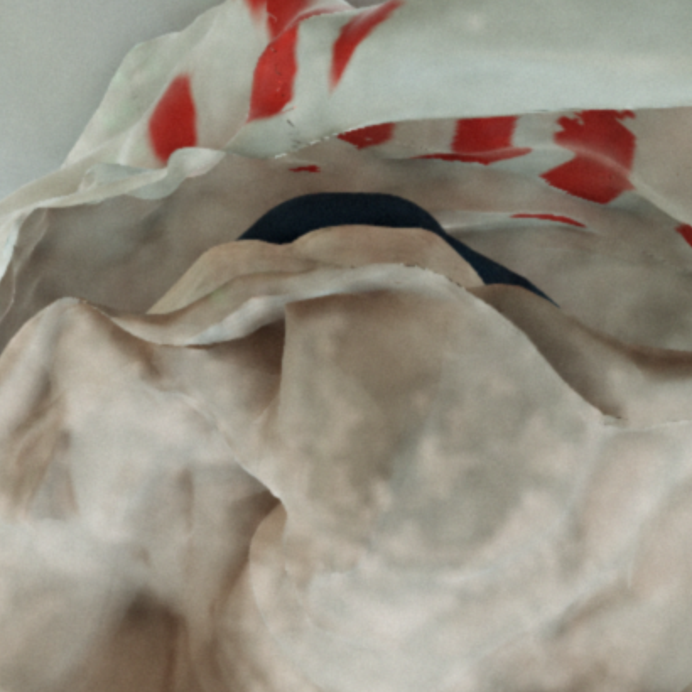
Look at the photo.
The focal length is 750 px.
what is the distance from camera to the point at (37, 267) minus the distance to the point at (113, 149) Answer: approximately 4.3 cm
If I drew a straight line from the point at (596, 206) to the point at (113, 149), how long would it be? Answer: approximately 16.6 cm
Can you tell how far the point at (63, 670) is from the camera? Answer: approximately 13.8 cm
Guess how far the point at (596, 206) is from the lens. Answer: approximately 26.4 cm
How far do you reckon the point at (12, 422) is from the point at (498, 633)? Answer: approximately 9.0 cm
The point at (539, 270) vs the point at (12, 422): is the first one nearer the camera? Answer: no
